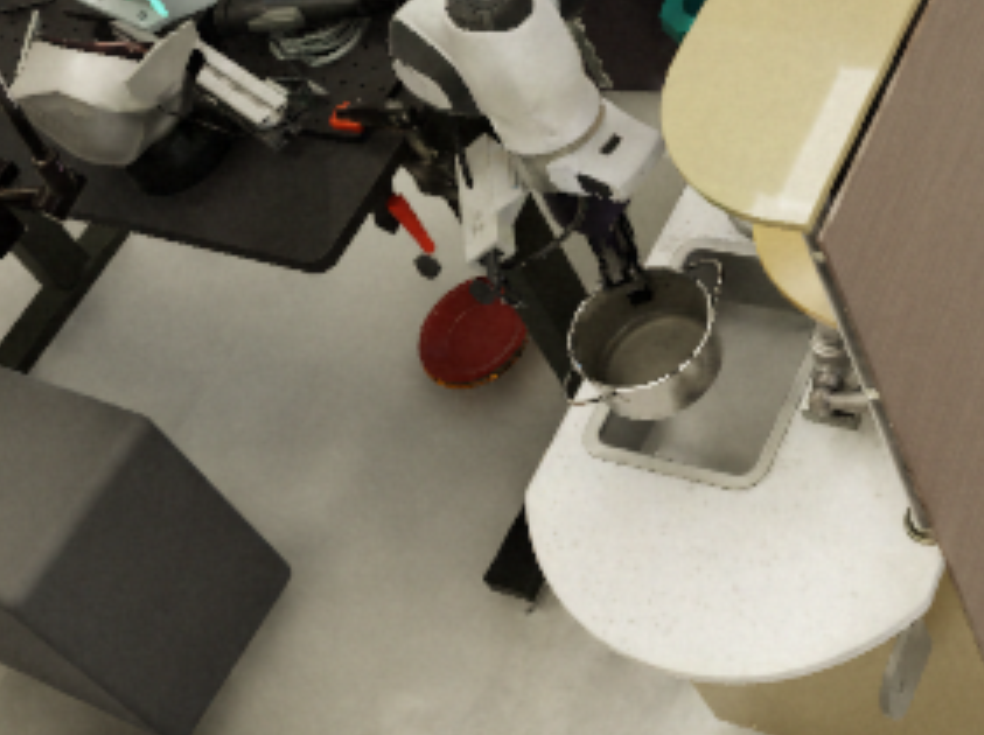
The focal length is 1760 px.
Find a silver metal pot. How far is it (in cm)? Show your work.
Pixel: (604, 334)
Edge pixels: (568, 339), (721, 339)
Apparent size = 721 - 568 = 153 px
True size ≈ 13.5 cm
Depth = focal length × true size / apparent size = 1760 × 13.5 / 153 = 155.3 cm
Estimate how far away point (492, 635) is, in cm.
216.5
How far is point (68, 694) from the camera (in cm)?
228.1
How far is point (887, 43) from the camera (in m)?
1.18
